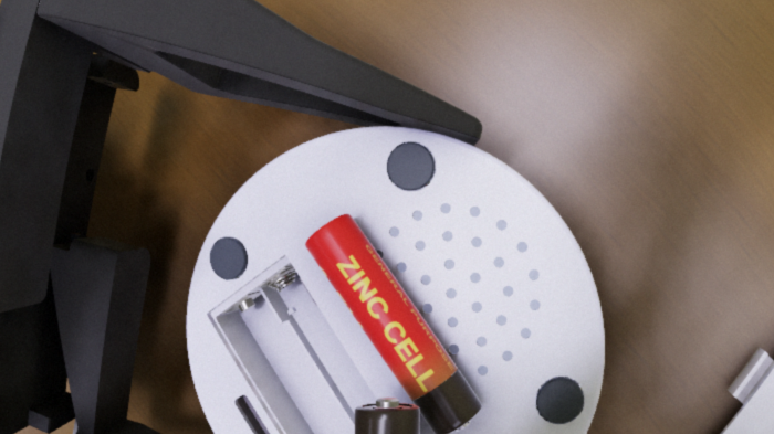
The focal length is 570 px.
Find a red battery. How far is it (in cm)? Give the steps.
Position in the image: (362, 274)
Edges: (324, 224), (464, 427)
Apparent size = √((464 - 324)² + (427 - 224)²) = 247 px
Actual size ≈ 4.3 cm
Depth = focal length · actual size / apparent size = 570 · 4.3 / 247 = 9.9 cm
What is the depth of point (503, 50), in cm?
13.3
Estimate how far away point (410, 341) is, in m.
0.10
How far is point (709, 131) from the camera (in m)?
0.12
